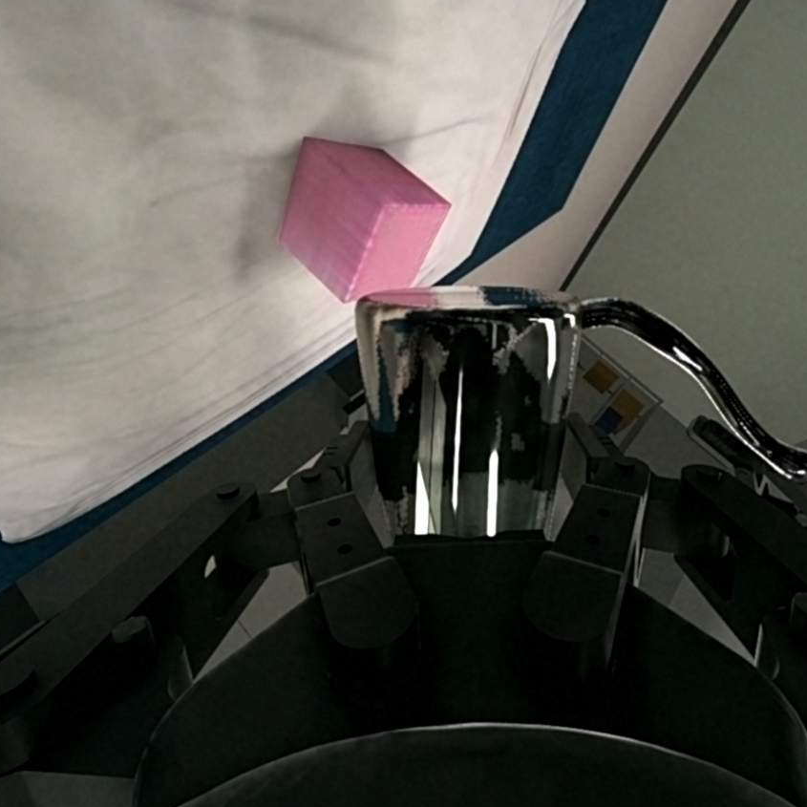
range to the pink cube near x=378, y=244 from gripper tips = 14.5 cm
